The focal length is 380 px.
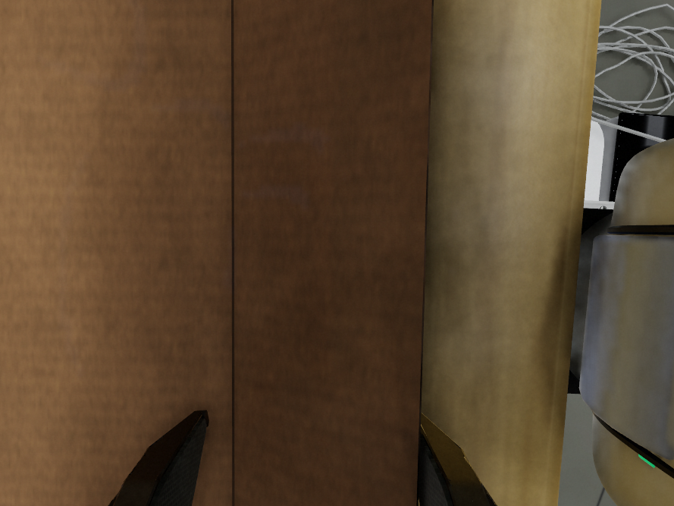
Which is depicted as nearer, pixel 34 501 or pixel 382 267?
pixel 382 267

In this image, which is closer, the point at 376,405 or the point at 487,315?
the point at 376,405

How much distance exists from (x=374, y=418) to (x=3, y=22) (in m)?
0.157

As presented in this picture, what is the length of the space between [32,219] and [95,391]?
5.7 cm

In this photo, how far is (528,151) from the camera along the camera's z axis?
120 millimetres

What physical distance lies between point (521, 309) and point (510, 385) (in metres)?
0.025

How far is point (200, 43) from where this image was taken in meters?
0.111

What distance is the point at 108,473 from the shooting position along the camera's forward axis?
120 millimetres

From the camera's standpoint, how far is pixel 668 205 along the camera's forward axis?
0.334 ft

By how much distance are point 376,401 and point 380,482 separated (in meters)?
0.022

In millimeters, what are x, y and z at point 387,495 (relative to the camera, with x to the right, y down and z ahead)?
(13, 64, 101)

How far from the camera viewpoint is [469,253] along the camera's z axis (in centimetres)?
12.2

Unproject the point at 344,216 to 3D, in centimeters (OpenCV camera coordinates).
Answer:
(0.2, -1.0, 10.1)

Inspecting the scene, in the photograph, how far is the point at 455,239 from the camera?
12.1cm

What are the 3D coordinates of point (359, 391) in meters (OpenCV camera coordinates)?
(0.006, 0.037, 0.102)

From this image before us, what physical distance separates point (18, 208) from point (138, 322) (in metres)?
0.051

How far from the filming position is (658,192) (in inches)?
4.14

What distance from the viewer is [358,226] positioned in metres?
0.100

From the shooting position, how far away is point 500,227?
0.121 meters

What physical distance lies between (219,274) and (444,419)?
0.283ft
